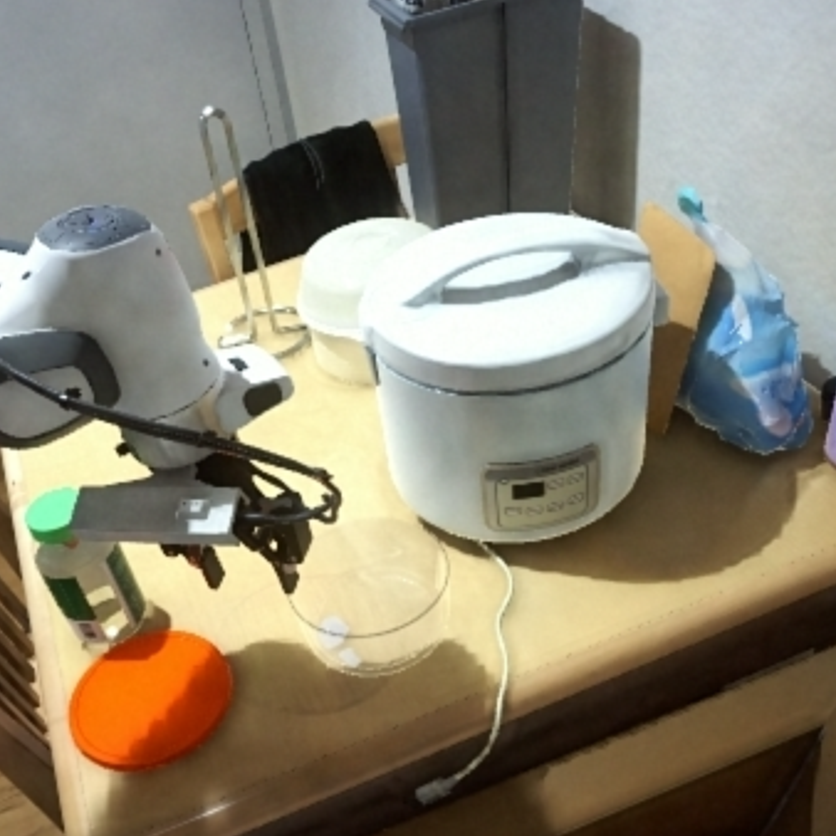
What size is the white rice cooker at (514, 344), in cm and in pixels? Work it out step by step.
Physical span ≈ 32.8 cm
Opposite edges: (514, 213), (514, 541)
Span in the image = 541 - 213 = 328 px
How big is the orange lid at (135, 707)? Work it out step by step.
Physical span ≈ 15.5 cm
Opposite edges: (74, 739), (227, 662)
Span in the image = √((227 - 74)² + (739 - 662)²) = 171 px
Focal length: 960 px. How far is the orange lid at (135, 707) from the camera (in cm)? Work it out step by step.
Depth = focal length × physical span / span in the image = 960 × 15.5 / 171 = 87.0 cm
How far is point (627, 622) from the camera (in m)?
0.881
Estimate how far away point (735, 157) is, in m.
1.092
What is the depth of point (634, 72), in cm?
121.2
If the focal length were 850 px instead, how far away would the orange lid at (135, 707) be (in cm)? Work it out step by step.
Depth = focal length × physical span / span in the image = 850 × 15.5 / 171 = 77.0 cm
